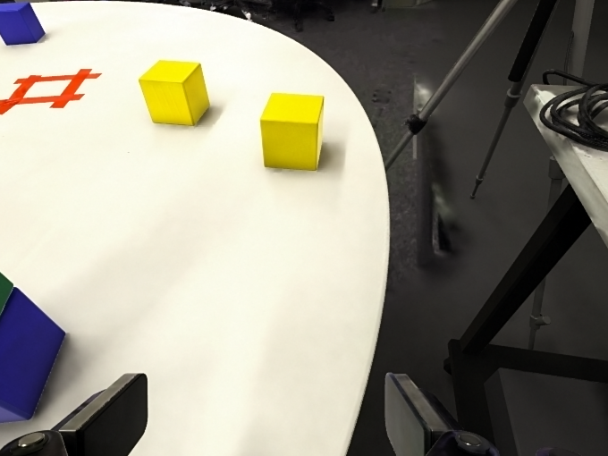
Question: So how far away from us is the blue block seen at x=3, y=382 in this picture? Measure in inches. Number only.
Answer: 6.2

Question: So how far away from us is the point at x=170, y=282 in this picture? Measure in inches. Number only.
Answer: 9.2

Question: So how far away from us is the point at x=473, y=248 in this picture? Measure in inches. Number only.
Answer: 47.6

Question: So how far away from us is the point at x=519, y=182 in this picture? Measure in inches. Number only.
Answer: 57.0

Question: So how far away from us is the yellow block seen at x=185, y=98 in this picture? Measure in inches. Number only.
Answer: 13.9

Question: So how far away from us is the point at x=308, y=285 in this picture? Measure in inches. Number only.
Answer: 9.1

